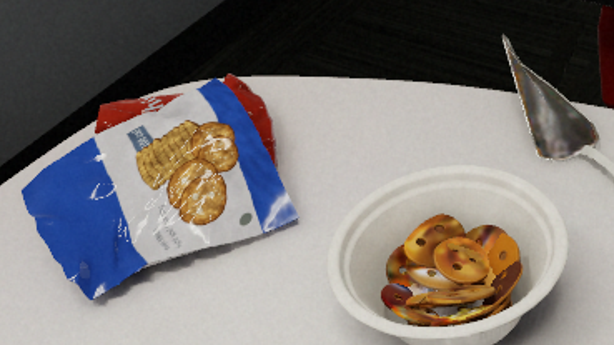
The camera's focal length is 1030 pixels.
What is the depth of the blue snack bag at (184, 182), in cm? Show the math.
Actual size ≈ 17.3 cm
Edges: (48, 247), (263, 145)
Apparent size = √((263 − 48)² + (247 − 145)²) = 238 px
Distance = focal length × actual size ÷ apparent size = 1030 × 17.3 ÷ 238 = 74.9 cm
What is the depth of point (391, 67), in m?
2.241
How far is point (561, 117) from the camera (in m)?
0.764
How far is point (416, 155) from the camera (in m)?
0.782
